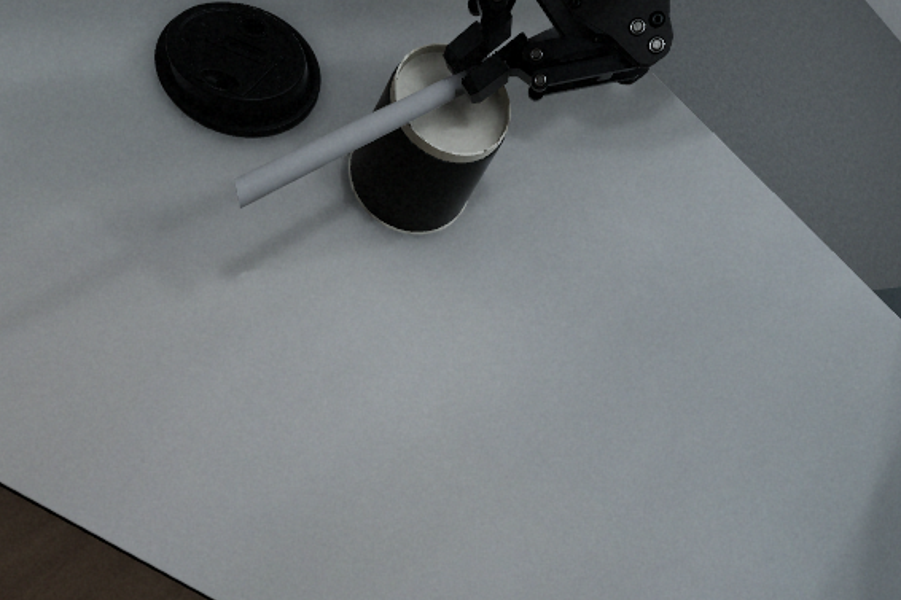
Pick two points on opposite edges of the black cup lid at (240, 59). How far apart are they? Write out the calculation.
Actual size ≈ 8.2 cm
Edges: (217, 131), (258, 7)
Apparent size = √((258 - 217)² + (131 - 7)²) = 131 px
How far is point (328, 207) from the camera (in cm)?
25.0
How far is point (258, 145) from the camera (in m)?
0.243
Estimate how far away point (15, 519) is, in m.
0.167
